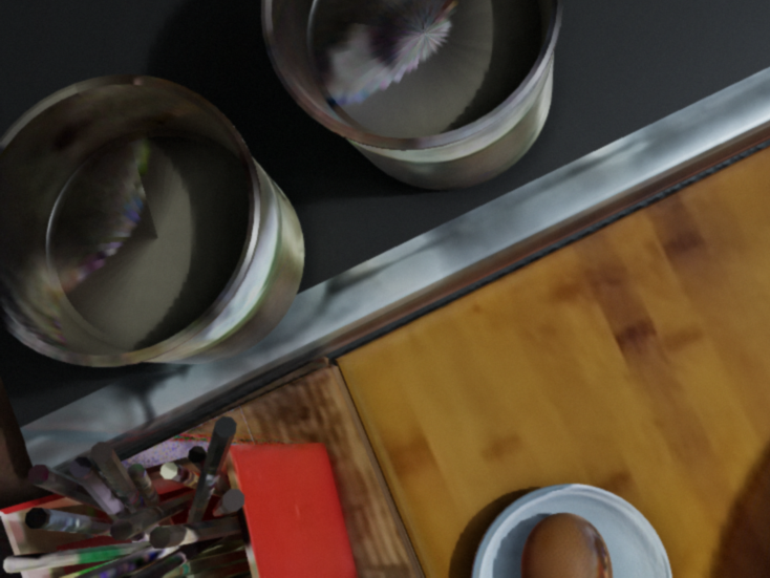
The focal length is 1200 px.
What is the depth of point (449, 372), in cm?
62.3
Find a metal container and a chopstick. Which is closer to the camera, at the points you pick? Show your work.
Metal container: pixel (177, 227), depth ≈ 55.4 cm
Chopstick: pixel (51, 558), depth ≈ 41.3 cm
Compare the depths: 41.3 < 55.4
Closer to the camera: chopstick
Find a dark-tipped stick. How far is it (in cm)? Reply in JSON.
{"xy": [31, 520], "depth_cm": 36.1}
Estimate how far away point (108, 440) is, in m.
0.599
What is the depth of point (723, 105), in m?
0.621
